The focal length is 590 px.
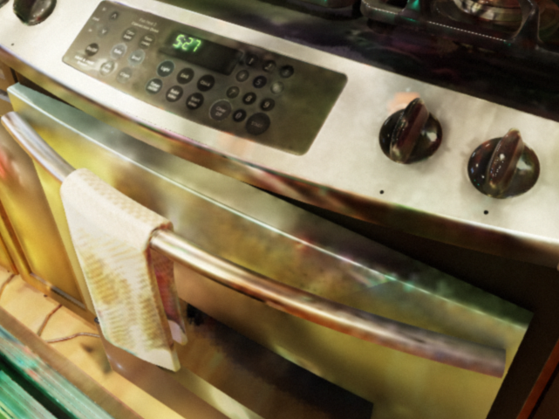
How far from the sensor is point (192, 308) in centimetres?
84.2

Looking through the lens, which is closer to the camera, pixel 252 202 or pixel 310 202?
pixel 310 202

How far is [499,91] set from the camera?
49.5cm

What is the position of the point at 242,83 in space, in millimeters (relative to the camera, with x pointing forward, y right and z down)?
(549, -34, -118)

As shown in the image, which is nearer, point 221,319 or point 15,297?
point 221,319

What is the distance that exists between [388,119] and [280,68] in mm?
120

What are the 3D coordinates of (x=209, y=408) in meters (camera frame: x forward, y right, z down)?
(1.098, -0.131, 0.374)

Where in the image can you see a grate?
(509, 45)

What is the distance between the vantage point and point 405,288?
566 mm

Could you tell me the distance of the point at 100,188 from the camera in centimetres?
70.5

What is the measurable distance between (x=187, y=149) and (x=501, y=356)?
0.349 metres

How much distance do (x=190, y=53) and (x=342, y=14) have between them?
0.162m

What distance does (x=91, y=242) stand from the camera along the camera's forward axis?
726mm

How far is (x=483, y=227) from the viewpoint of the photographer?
43.4 cm

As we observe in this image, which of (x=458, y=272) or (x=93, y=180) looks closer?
(x=458, y=272)

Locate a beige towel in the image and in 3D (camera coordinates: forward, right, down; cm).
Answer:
(122, 261), at (70.2, -18.8, 6.2)

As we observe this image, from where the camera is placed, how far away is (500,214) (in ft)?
1.421

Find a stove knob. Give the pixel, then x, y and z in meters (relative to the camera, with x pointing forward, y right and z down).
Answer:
(490,170), at (0.422, 0.152, -0.028)

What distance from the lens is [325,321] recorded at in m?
0.579

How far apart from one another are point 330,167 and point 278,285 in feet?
0.556
